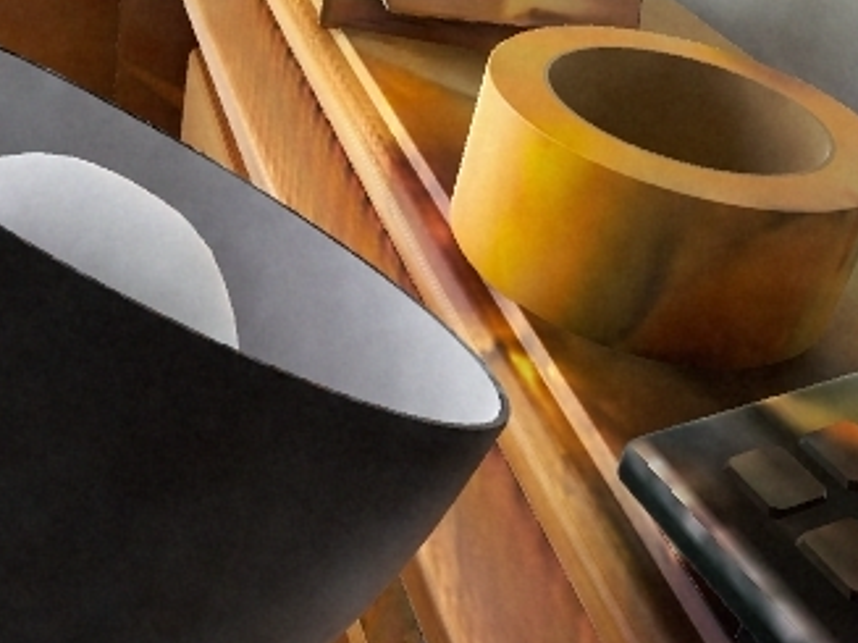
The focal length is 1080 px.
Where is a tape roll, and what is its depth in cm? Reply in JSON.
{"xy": [657, 177], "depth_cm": 25.7}
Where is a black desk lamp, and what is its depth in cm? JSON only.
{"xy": [111, 371], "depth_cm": 10.1}
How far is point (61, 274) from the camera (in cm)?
9.9
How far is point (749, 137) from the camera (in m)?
0.33
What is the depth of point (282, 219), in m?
0.22
